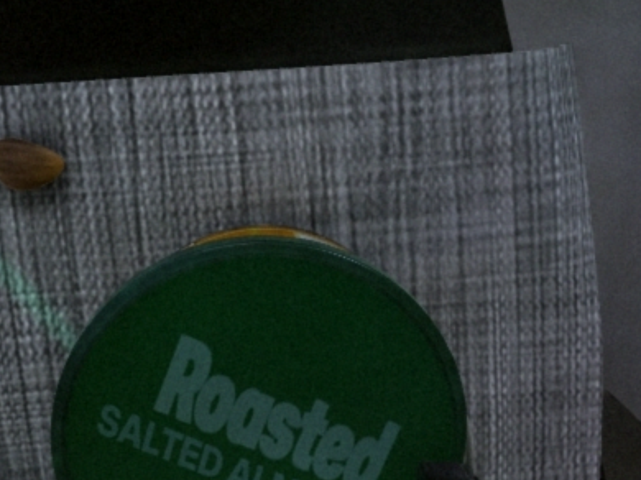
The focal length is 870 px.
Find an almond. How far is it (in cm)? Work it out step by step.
Pixel: (23, 171)
Opposite edges: (27, 141), (27, 190)
Size in the image = 190 - 141 = 49 px
True size: about 1.3 cm
Depth = focal length * true size / size in the image = 870 * 1.3 / 49 = 23.1 cm
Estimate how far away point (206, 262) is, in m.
0.174
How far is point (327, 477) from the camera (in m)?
0.188
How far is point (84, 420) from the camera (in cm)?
18.2
